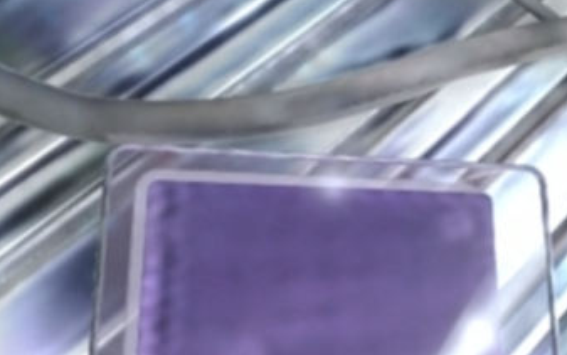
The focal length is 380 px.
- Tell me if pixel (352, 58) is nearer to the camera than 7 centimeters. Write 1 for yes and 0 for no.
- 0
- Which object has the greater depth, pixel (408, 93) or pixel (562, 158)?
- pixel (562, 158)
- How far does the camera sit from pixel (519, 49) (cm)?
- 13.1 centimeters
- What is the depth value of pixel (14, 148) (cm)?
- 12.8 centimeters
- What's the range from the camera to pixel (9, 140) (cm)?
- 12.8 centimeters
- Taking depth into account, what's the distance between pixel (9, 140) and pixel (352, 58) (cm)?
- 11.8 centimeters
- Find the real distance, not the image one, between pixel (14, 148) and pixel (408, 93). (in cm)
- 12.7 centimeters
- Range to pixel (539, 162) (cm)?
- 14.4 centimeters
